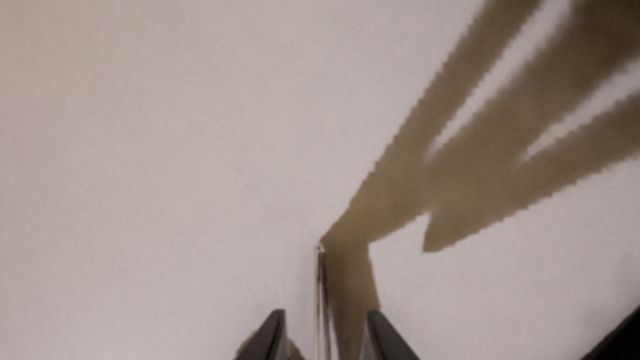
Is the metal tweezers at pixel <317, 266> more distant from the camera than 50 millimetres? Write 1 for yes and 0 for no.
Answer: 1
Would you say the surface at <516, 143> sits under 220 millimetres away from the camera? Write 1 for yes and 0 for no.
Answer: 1
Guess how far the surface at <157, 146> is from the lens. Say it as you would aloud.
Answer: one hundred three millimetres
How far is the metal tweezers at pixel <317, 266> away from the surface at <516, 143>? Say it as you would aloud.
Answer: sixty-eight millimetres
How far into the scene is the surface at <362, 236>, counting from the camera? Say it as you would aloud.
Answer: one hundred five millimetres
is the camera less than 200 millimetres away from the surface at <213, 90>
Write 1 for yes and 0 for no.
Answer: 1
